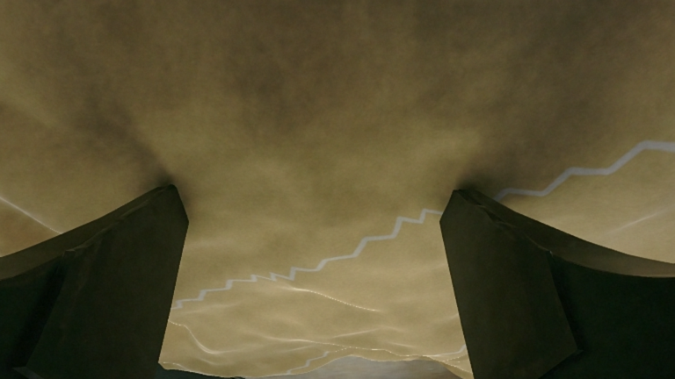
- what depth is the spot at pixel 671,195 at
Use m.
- 0.126 m
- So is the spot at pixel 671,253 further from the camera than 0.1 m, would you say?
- yep
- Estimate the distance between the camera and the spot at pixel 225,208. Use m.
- 0.140 m
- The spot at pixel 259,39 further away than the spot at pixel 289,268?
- nope
